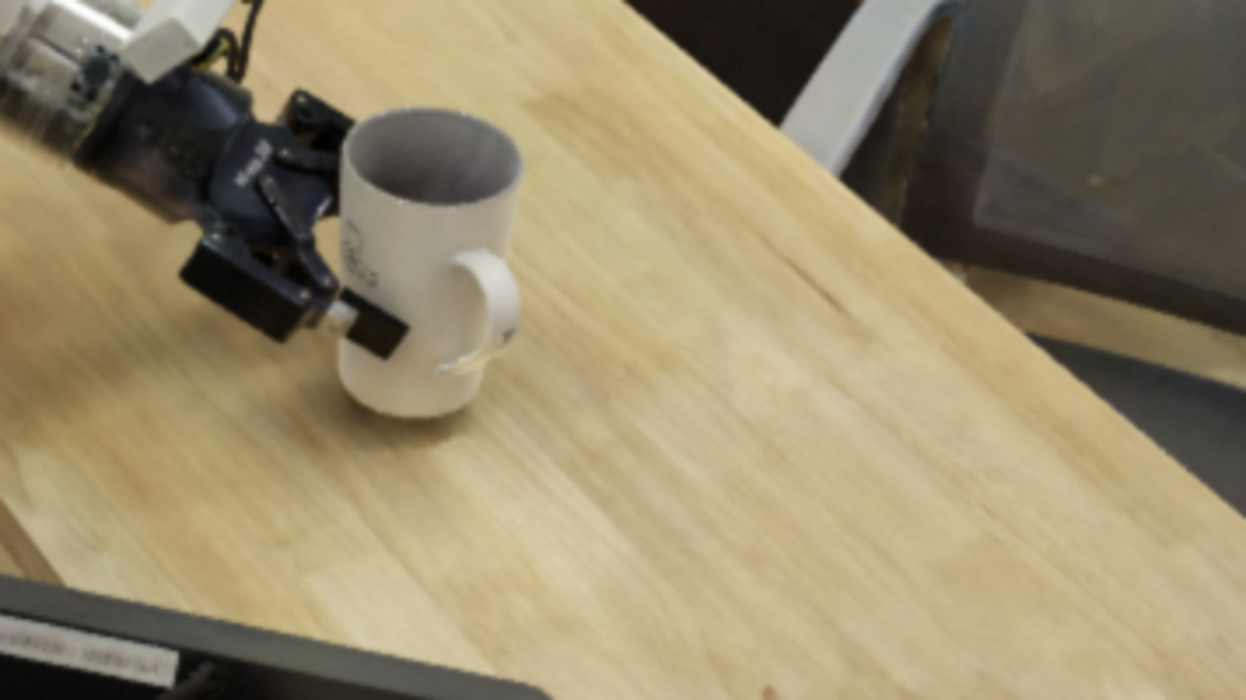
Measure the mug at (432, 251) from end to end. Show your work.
Actual size ≈ 14.6 cm
Edge pixels: (432, 105), (432, 415)
Size in pixels = 415 - 105 = 310 px
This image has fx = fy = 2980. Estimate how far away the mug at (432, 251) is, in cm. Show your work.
Depth = focal length * actual size / size in pixels = 2980 * 14.6 / 310 = 140.3 cm
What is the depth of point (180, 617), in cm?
77.2
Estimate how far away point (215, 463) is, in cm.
139.4
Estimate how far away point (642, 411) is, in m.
1.454
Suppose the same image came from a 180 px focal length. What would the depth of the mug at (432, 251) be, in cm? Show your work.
Depth = focal length * actual size / size in pixels = 180 * 14.6 / 310 = 8.5 cm
